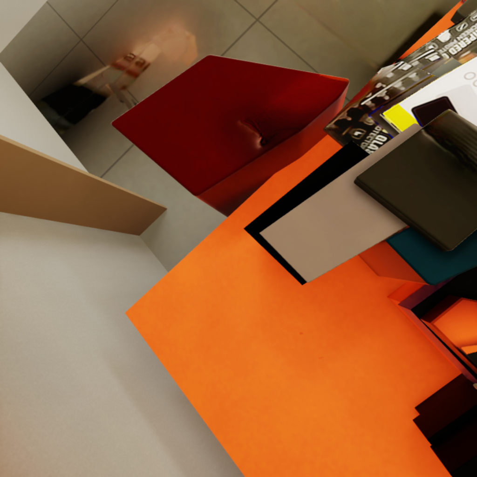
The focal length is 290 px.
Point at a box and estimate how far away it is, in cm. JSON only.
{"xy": [327, 231], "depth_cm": 23.8}
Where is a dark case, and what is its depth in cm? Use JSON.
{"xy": [443, 176], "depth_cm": 21.2}
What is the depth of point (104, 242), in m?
0.931
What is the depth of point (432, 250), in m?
0.220
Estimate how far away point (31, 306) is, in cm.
52.9
